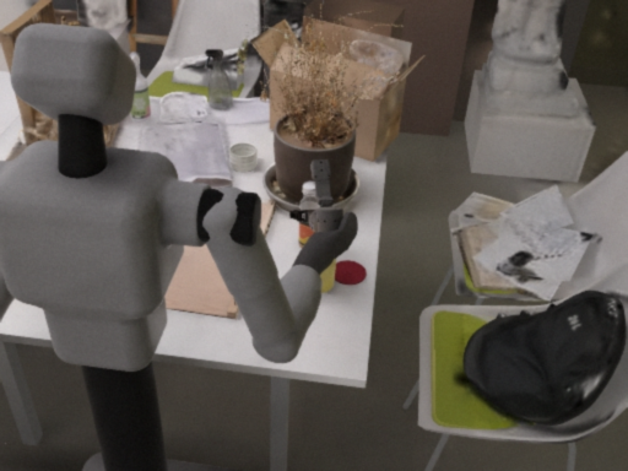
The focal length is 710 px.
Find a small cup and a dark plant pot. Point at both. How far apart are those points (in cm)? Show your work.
Small cup: at (242, 156), depth ≈ 211.3 cm
Dark plant pot: at (313, 129), depth ≈ 192.3 cm
Gap across the image ≈ 21.7 cm
Depth gap = 211.3 - 192.3 = 19.0 cm
Distance = sqrt(gap across the image^2 + depth gap^2) = sqrt(21.7^2 + 19.0^2) = 28.8 cm
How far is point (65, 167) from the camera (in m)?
1.060
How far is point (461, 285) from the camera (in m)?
2.220
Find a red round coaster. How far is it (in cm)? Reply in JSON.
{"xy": [358, 274], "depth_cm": 180.0}
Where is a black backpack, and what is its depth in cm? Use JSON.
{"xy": [519, 362], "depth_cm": 180.8}
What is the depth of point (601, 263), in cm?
222.8
